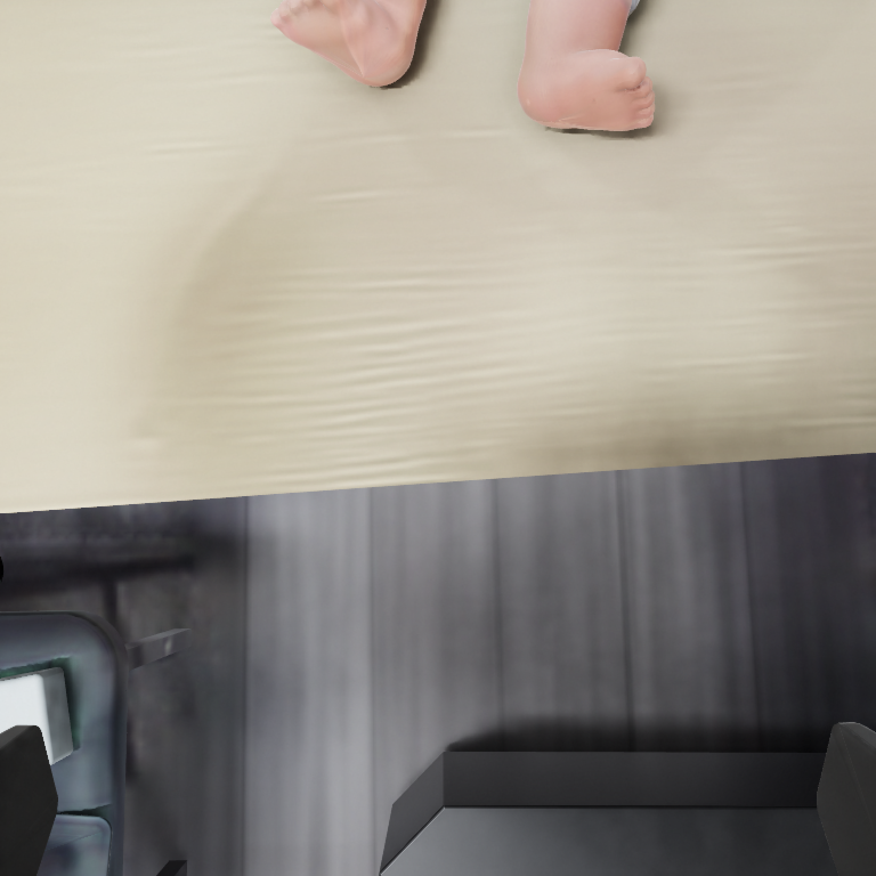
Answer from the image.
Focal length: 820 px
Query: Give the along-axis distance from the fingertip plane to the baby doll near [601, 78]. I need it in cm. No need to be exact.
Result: 25
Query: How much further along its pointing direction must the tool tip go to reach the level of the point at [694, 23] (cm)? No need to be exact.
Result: 32
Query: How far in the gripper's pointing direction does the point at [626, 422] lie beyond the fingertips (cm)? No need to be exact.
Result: 23
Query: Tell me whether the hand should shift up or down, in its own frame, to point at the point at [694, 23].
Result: up
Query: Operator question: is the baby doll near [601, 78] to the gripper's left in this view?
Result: No.
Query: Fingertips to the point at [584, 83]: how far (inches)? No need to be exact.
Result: 11
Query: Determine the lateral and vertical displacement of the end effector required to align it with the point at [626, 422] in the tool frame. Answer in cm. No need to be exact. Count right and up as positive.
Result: 8, -5
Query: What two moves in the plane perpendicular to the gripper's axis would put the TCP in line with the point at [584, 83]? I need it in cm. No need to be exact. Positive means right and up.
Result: 5, 8
